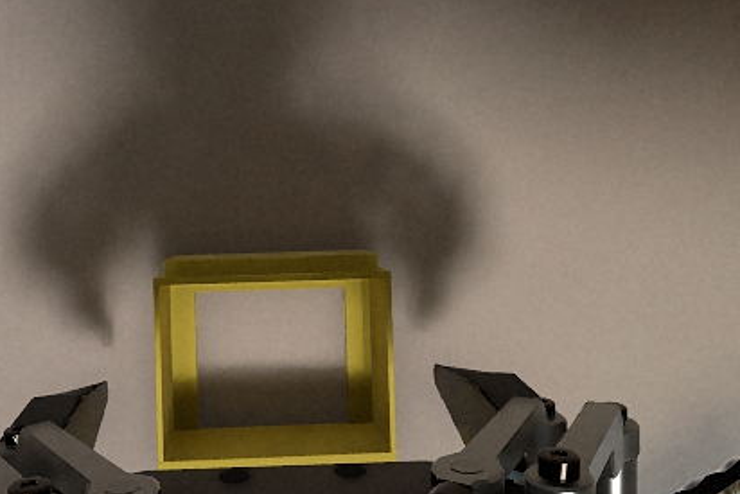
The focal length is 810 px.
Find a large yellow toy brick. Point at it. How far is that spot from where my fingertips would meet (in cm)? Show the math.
Where the fingertips would meet: pixel (272, 375), depth ~ 23.3 cm
Large yellow toy brick: pixel (370, 403), depth ~ 24.6 cm
Forward = object depth - fingertip depth = 24.6 - 23.3 = 1.3 cm
Right of the fingertips ~ 3.0 cm
Down from the fingertips ~ 1.1 cm
Total distance = sqrt(forward**2 + right**2 + down**2) = sqrt(1.3**2 + 3.0**2 + 1.1**2) = 3.4 cm
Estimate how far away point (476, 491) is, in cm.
11.8
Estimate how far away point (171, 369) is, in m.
0.242
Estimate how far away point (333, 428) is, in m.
0.241
